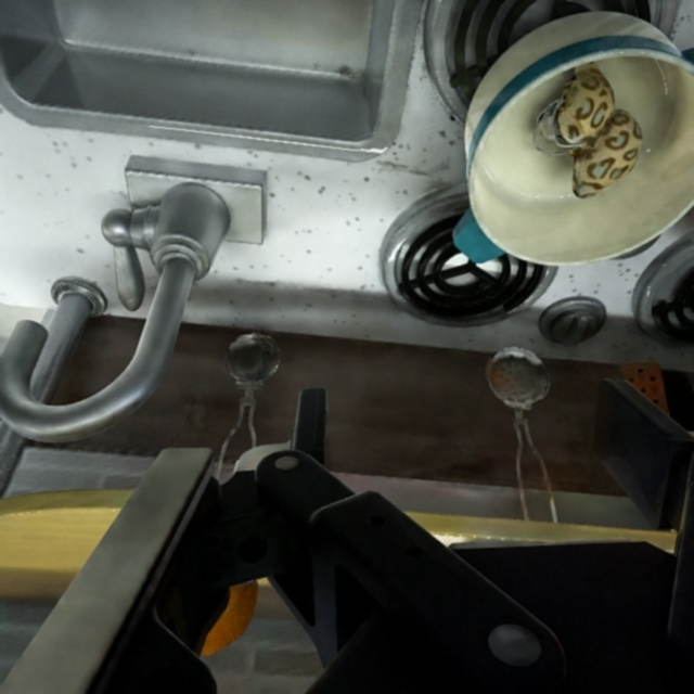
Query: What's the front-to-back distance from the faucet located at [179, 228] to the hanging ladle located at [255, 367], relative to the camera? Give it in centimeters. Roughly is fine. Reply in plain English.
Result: From the viewpoint, the hanging ladle located at [255, 367] is farther than the faucet located at [179, 228] by approximately 7 cm.
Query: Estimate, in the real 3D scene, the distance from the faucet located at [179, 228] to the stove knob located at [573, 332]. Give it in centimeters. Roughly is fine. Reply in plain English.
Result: The distance from the faucet located at [179, 228] to the stove knob located at [573, 332] is 32 cm.
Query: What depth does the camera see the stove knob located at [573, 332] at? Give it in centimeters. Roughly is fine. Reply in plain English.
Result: The stove knob located at [573, 332] is at a depth of 48 cm.
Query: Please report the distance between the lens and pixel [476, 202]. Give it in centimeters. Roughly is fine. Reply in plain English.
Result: The estimated depth of pixel [476, 202] from the camera is 33 cm.
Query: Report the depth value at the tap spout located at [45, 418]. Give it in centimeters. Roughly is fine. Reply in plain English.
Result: Seen from the camera, the tap spout located at [45, 418] lies at a depth of 30 cm.
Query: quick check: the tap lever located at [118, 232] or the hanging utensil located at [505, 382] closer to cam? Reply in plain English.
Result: Between the hanging utensil located at [505, 382] and the tap lever located at [118, 232], the nearer to the camera turns out to be the tap lever.
